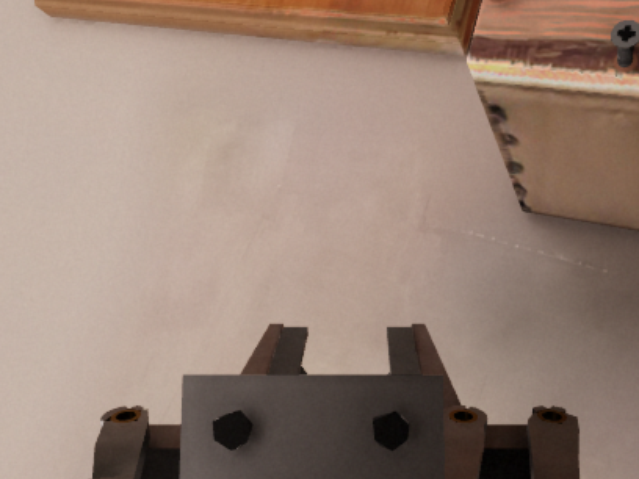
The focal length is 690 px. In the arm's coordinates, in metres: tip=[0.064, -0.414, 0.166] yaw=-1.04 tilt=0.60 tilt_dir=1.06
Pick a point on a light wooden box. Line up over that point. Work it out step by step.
Light wooden box: at (624, 141)
Where the gripper would land: (438, 382)
Offset right in the image ≈ 0.086 m
Offset up in the image ≈ 0.069 m
Image right, in the arm's axes = (cos(yaw), sin(yaw)) = (cos(-1.04), sin(-1.04)) = (0.506, -0.862)
Image up, in the arm's axes = (-sin(yaw), cos(yaw)) = (0.862, 0.506)
Move = offset right * image right + offset up * image up = 0.086 * (0.506, -0.862) + 0.069 * (0.862, 0.506) = (0.103, -0.039) m
Goal = tip + move = (0.064, -0.414) + (0.103, -0.039) = (0.167, -0.453) m
Distance to move = sqrt(0.103^2 + (-0.039)^2) = 0.110 m
Lined up before the move (within 0.02 m)? 0.110 >= 0.02, so no
